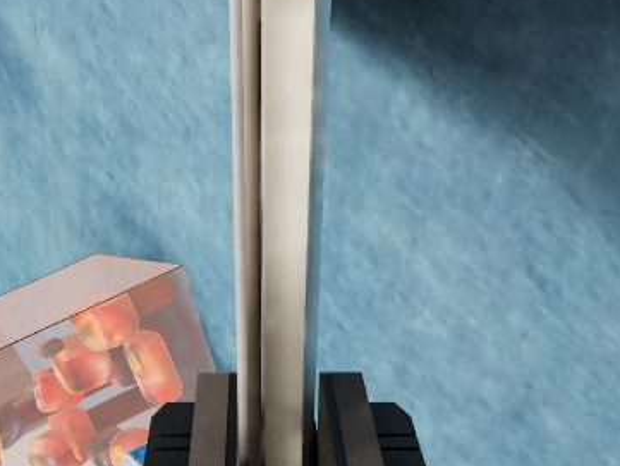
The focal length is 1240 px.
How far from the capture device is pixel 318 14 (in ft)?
0.412

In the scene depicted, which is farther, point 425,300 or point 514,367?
point 425,300

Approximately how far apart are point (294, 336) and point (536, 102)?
0.152 meters

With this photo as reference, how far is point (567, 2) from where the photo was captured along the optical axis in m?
0.270

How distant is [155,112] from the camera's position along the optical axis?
45.3 centimetres

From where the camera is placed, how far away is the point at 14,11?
1.731 ft

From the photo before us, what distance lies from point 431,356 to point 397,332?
0.015 metres

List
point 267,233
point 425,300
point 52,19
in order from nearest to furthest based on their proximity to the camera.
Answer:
point 267,233
point 425,300
point 52,19

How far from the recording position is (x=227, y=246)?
1.461 feet

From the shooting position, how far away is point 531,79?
28.8cm

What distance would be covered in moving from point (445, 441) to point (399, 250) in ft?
0.203

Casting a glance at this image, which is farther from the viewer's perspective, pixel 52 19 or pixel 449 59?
pixel 52 19

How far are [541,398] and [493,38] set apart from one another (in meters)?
0.098

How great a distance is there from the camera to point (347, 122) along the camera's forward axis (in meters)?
0.355

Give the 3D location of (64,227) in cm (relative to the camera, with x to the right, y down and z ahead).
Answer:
(-11.5, -0.2, 57.6)

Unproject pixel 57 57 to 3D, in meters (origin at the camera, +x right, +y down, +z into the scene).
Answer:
(-0.105, -0.073, 0.508)

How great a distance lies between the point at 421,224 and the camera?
1.129ft

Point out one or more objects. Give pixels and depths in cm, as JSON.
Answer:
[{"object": "silver laptop", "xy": [267, 176], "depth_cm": 13.7}]
